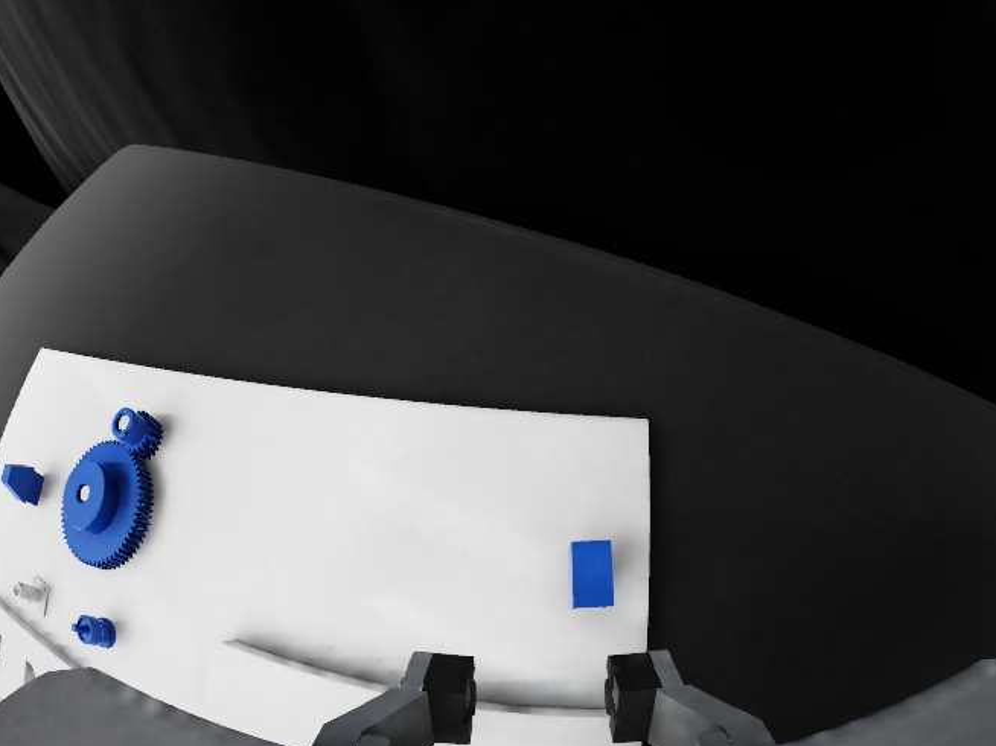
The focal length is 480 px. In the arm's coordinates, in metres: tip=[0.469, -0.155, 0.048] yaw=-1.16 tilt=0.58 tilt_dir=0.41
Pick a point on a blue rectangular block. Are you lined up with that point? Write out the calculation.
Blue rectangular block: at (597, 588)
Spot straight below the gripper: (538, 659)
Error right in the picture ≈ 0.017 m
Error up in the picture ≈ 0.024 m
Picture right, in the arm's axes = (cos(yaw), sin(yaw)) = (cos(-1.16), sin(-1.16)) = (0.399, -0.917)
Picture up, in the arm's axes = (-sin(yaw), cos(yaw)) = (0.917, 0.399)
Move = error right * picture right + error up * picture up = 0.017 * (0.399, -0.917) + 0.024 * (0.917, 0.399) = (0.029, -0.006) m
New position = tip + move = (0.469, -0.155) + (0.029, -0.006) = (0.498, -0.161) m
Distance to move = sqrt(0.029^2 + (-0.006)^2) = 0.030 m
Lined up (within 0.02 m)? 0.030 >= 0.02, so no
